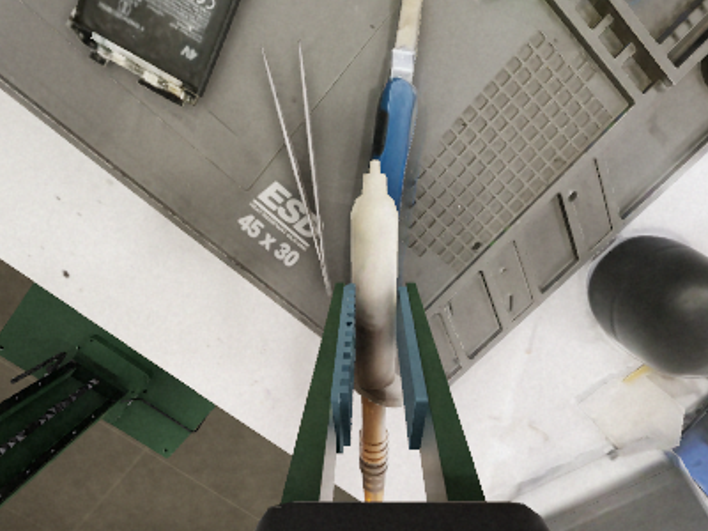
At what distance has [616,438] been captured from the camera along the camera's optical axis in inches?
7.77

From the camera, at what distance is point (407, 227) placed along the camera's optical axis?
0.546ft

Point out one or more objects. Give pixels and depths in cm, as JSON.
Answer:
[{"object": "blue utility knife", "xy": [392, 114], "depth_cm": 13.7}, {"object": "white paper scrap", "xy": [618, 411], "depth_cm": 19.0}, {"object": "black phone battery", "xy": [177, 20], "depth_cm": 13.7}, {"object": "pale syringe", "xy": [374, 450], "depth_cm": 12.1}]

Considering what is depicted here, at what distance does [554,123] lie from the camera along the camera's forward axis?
147 millimetres

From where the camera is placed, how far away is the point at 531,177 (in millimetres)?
156

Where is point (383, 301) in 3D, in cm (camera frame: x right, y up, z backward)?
(1.1, -1.3, -10.6)

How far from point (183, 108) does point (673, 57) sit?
0.258m

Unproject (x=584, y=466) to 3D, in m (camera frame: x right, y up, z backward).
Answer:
(0.168, -0.143, -0.206)

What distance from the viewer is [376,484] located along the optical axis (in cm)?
12.5

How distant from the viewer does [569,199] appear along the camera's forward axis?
15.3 cm

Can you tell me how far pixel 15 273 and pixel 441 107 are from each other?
4.619 ft

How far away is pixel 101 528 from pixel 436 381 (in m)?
1.899

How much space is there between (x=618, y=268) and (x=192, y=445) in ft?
4.647

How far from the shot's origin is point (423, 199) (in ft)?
0.530

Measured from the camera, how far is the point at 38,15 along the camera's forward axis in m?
0.145

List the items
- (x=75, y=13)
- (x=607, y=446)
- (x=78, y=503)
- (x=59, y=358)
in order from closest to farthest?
(x=75, y=13) < (x=607, y=446) < (x=59, y=358) < (x=78, y=503)

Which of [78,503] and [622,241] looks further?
[78,503]

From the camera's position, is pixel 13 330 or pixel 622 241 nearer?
pixel 622 241
